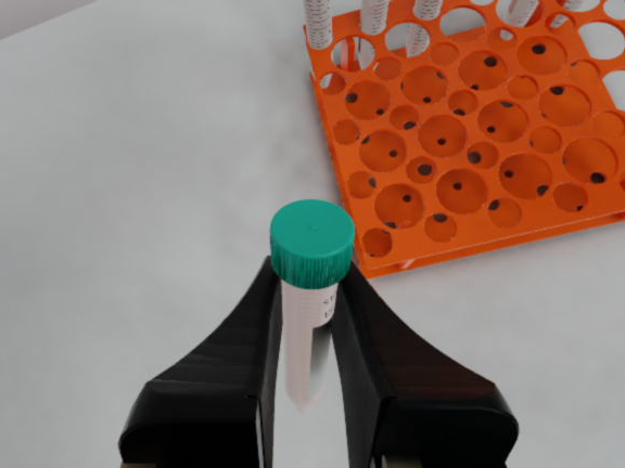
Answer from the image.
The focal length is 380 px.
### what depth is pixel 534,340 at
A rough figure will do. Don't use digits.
Ten inches

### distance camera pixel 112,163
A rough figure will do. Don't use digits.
Twelve inches

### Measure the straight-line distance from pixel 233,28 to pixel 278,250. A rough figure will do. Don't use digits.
Twelve inches

